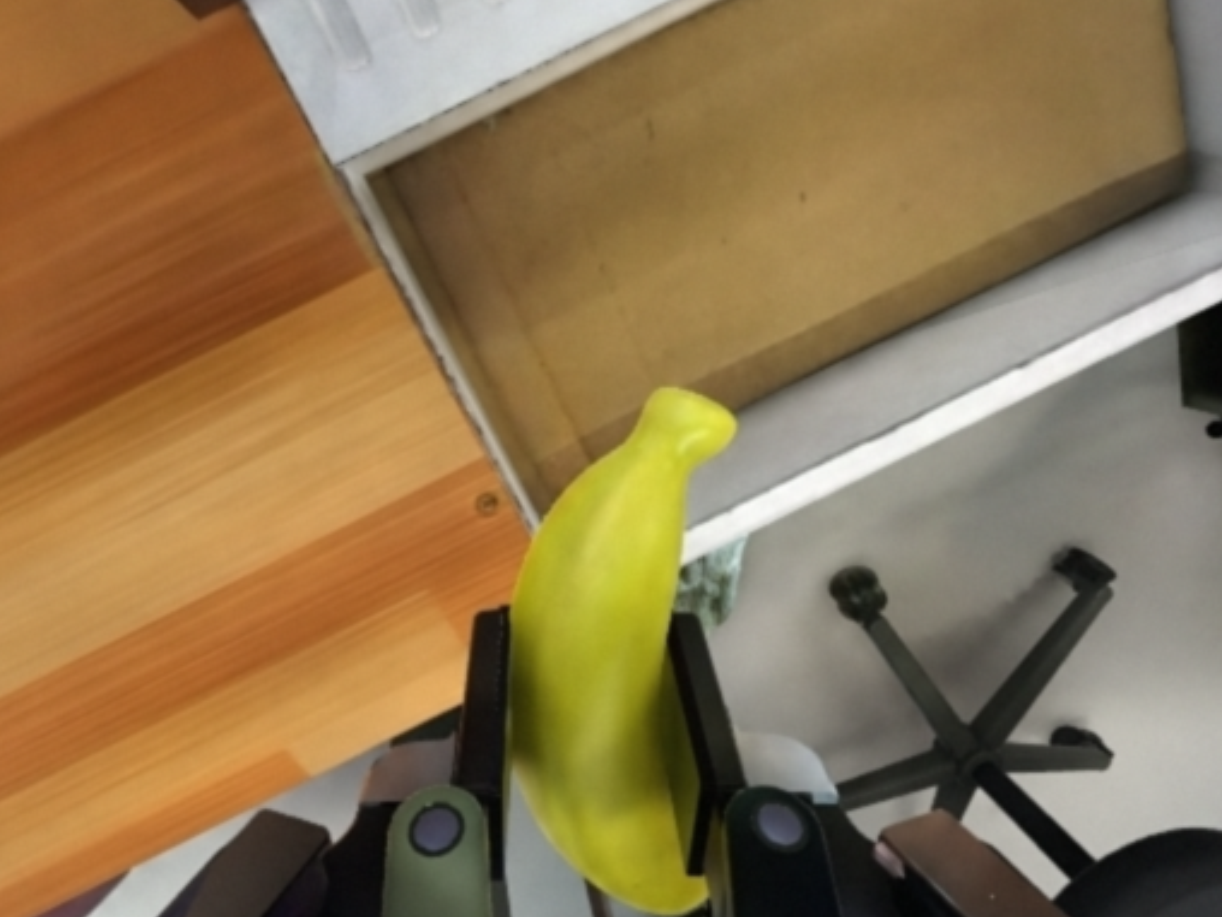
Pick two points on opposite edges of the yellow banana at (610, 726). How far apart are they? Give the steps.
True size ≈ 7.6 cm
Edge pixels: (601, 890), (627, 440)
Size in the image = √((627 - 601)² + (890 - 440)²) = 451 px
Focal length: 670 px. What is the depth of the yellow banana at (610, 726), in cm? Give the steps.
Depth = focal length × true size / size in the image = 670 × 7.6 / 451 = 11.3 cm
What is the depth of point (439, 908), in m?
0.07
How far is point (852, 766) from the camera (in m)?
1.12
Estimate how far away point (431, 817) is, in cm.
8.2
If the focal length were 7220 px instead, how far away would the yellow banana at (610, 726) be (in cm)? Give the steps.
Depth = focal length × true size / size in the image = 7220 × 7.6 / 451 = 121.7 cm
